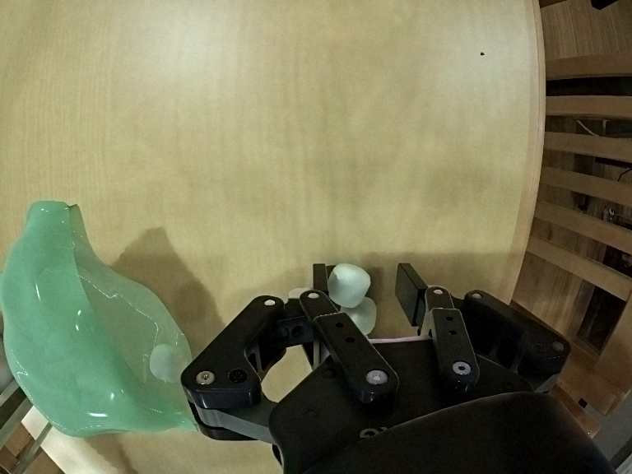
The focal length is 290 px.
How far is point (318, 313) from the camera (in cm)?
10.8
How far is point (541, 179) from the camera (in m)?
0.282
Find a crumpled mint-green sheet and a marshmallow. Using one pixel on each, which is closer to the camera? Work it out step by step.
Crumpled mint-green sheet: at (108, 322), depth: about 18.9 cm
Marshmallow: at (348, 278), depth: about 16.1 cm
Depths: 16.1 < 18.9
Closer to the camera: marshmallow
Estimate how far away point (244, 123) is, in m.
0.153
